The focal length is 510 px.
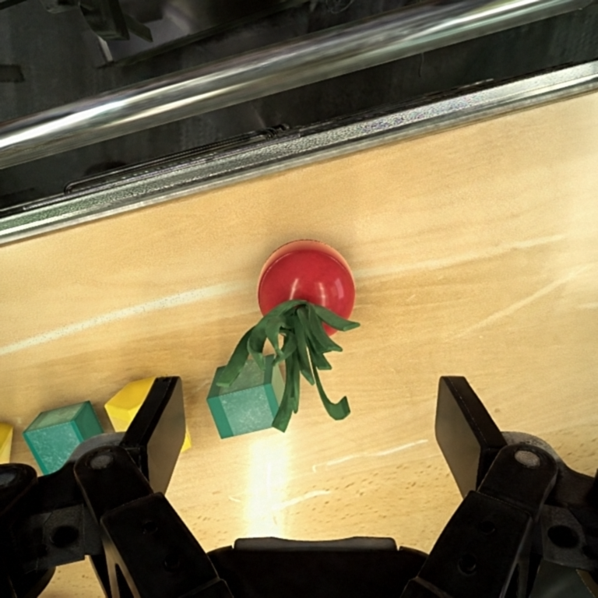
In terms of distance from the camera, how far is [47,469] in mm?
313

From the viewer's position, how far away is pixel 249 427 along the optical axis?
0.286m

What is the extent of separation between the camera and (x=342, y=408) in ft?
0.641

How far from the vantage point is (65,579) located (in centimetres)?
37.4

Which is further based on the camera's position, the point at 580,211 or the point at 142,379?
the point at 142,379

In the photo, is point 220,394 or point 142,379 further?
point 142,379

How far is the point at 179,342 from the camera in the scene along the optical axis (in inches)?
12.28

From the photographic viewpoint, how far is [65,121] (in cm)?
28.9

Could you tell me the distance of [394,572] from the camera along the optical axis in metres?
0.087

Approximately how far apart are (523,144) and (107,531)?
0.269 metres

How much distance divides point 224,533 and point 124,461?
0.280m

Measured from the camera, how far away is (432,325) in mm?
307

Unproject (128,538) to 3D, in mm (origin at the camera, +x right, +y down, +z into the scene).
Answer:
(-29, 40, 86)

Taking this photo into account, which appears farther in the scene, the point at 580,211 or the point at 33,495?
the point at 580,211

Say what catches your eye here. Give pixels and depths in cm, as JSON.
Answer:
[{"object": "red toy radish", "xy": [312, 308], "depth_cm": 22.3}]

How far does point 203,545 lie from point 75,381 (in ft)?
0.487

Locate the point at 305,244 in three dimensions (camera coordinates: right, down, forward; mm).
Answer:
(3, -28, 260)

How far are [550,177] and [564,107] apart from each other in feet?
0.118
